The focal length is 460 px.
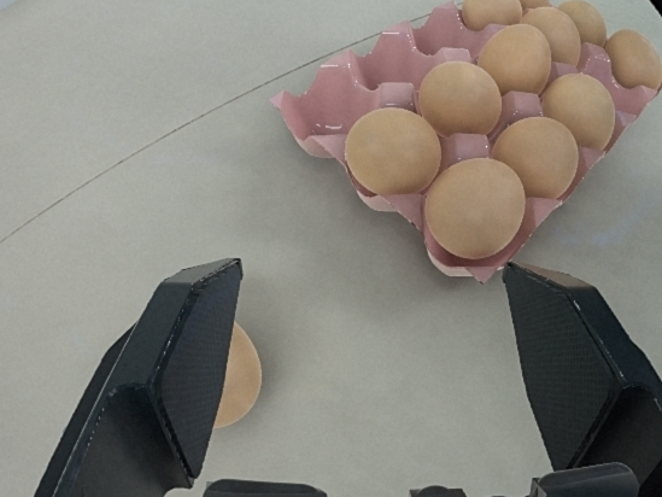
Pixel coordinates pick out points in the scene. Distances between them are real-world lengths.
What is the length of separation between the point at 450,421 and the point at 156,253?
16.4 cm

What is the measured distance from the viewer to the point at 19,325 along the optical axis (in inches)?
8.15

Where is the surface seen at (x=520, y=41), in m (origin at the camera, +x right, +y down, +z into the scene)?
(0.100, -0.111, 0.215)

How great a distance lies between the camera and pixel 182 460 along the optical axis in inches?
2.73

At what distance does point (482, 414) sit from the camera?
0.598ft

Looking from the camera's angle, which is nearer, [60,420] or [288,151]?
[60,420]

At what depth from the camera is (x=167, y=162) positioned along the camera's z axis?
0.26 m

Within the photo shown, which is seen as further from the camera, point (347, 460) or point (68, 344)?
point (68, 344)

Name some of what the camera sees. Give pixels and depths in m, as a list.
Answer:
- egg (484, 202): 0.169 m

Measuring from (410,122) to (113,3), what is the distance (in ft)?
1.18

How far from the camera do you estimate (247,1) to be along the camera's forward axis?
352mm

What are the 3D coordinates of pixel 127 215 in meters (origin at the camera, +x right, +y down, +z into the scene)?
(-0.114, -0.019, 0.240)

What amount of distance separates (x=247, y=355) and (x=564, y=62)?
24.2cm

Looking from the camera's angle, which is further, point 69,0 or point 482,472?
point 69,0

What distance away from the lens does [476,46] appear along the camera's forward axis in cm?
26.6

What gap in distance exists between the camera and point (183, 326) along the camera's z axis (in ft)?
0.23

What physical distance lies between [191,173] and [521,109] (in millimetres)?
183

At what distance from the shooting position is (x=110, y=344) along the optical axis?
0.663 ft
